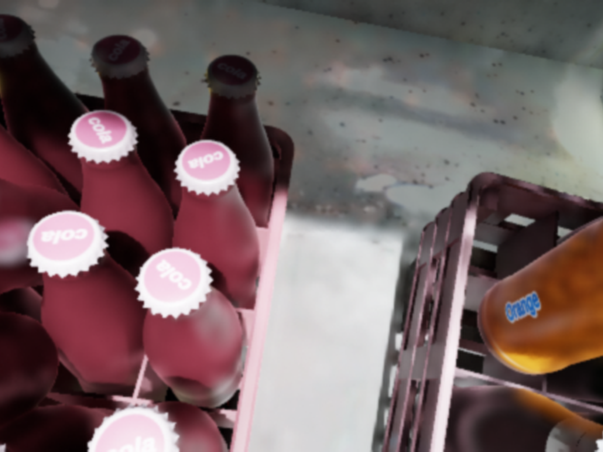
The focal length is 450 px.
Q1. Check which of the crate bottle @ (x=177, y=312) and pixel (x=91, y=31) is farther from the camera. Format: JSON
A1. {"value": "pixel (x=91, y=31)"}

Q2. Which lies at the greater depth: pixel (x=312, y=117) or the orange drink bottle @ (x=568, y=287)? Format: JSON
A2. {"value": "pixel (x=312, y=117)"}

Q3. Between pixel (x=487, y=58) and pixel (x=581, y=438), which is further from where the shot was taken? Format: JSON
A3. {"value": "pixel (x=487, y=58)"}

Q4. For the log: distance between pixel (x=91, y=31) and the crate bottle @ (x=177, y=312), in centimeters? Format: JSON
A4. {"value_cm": 51.5}

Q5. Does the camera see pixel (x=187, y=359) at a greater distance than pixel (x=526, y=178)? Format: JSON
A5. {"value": false}

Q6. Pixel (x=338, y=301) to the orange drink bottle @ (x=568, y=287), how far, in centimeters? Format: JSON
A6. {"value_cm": 25.4}

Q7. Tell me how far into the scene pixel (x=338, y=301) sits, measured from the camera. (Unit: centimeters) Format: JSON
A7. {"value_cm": 42.4}

